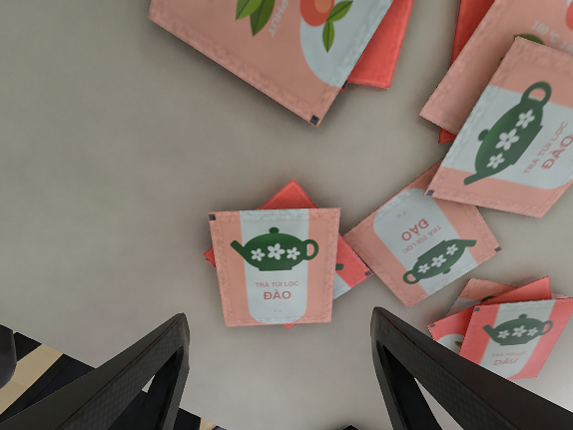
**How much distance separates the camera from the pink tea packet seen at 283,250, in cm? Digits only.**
12.0

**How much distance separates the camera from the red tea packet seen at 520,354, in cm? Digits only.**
15.9

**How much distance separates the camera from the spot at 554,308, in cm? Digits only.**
14.8

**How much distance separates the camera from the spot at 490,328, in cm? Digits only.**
15.1

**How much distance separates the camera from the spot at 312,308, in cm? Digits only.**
13.7

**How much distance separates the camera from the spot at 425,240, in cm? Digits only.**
13.5

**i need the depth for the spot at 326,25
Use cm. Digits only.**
8.8

